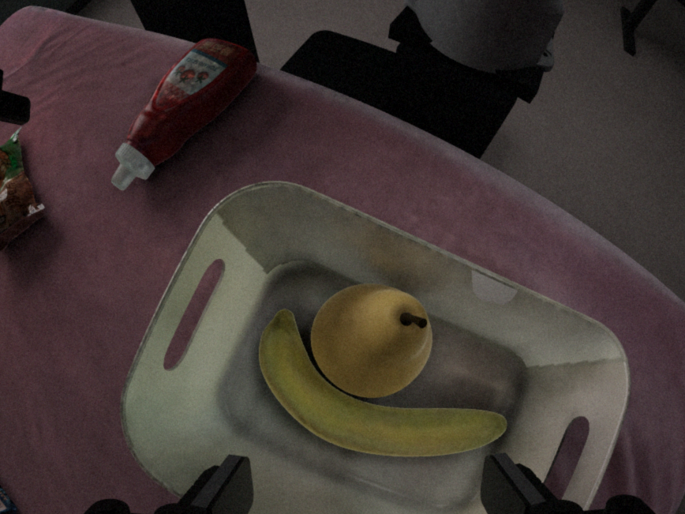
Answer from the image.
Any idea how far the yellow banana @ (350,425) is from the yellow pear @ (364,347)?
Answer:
About 0.069 m.
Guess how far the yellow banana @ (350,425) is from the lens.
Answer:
About 0.206 m.
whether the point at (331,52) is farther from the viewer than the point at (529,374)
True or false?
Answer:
True.
